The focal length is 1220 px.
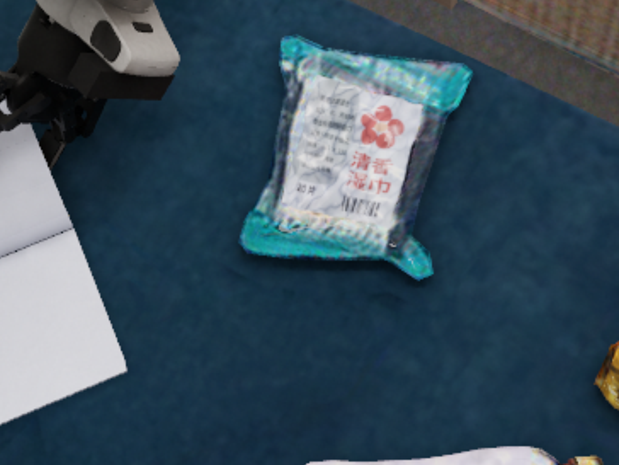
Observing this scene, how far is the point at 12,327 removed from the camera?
1043 mm

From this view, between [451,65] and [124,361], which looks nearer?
[124,361]

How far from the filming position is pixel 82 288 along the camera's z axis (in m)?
1.056

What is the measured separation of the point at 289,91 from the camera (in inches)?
44.03

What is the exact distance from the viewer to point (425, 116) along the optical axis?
1.089 metres

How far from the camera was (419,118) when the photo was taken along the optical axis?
1.085 m

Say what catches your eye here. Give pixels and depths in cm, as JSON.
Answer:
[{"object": "notebook", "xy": [50, 343], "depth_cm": 103.5}]

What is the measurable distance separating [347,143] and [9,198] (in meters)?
0.302

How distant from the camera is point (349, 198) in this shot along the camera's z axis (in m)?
1.042

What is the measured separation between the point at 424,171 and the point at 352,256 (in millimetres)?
103

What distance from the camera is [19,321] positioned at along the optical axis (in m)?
1.046

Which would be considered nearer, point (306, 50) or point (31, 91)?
point (31, 91)

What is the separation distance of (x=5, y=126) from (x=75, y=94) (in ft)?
0.241

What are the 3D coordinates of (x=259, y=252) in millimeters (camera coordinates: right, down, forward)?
(-43, 18, 1048)

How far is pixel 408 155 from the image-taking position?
106.9 cm

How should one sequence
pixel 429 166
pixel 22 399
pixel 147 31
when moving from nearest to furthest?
pixel 147 31 → pixel 22 399 → pixel 429 166

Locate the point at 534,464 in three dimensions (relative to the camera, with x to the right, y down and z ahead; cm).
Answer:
(16.5, 17.0, 90.9)

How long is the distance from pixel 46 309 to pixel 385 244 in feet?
0.978
